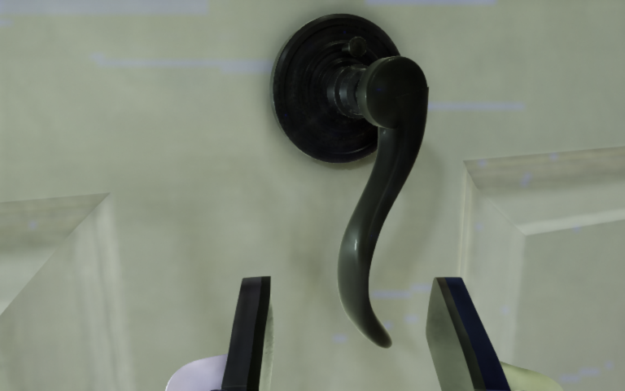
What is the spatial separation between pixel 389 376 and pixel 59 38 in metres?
0.228

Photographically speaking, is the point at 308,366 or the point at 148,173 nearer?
the point at 148,173

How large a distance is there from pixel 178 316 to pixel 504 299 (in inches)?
7.60

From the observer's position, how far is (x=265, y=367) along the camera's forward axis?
0.102m

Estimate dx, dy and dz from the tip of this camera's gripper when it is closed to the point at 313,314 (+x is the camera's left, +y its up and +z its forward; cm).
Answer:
(1.0, -3.0, 10.4)

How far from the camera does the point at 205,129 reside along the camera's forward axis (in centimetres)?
19.4

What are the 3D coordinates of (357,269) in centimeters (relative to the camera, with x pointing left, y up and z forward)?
(-1.7, -2.7, 16.9)

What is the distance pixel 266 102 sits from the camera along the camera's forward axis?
0.200 m

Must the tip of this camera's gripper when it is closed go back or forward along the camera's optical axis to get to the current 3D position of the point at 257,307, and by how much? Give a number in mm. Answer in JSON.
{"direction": "back", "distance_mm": 18}

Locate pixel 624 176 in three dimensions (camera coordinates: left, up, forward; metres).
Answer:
(-0.205, 0.013, 0.303)

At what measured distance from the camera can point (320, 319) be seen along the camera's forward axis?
9.25 inches

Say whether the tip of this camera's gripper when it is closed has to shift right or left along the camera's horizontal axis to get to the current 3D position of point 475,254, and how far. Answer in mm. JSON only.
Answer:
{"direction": "right", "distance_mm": 86}

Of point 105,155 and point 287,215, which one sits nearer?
point 105,155

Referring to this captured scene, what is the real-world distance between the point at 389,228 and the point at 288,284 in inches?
2.32

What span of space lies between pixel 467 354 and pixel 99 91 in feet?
0.518

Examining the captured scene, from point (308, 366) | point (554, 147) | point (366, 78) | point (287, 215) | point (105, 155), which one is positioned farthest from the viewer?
point (554, 147)

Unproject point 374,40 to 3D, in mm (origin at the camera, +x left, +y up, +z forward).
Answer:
(-28, 69, 204)

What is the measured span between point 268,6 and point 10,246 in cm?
14.4

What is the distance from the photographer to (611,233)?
296mm

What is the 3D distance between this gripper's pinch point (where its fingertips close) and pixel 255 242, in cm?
9.3

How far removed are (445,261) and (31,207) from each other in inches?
7.90

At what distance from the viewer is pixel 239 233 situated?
21.0 centimetres

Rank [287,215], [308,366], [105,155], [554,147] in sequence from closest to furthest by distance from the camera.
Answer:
[105,155], [287,215], [308,366], [554,147]

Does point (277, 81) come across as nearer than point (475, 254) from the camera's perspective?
Yes

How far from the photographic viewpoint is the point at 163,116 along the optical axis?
0.187 m

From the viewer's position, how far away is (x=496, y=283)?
280mm

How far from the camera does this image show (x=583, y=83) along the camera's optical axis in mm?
260
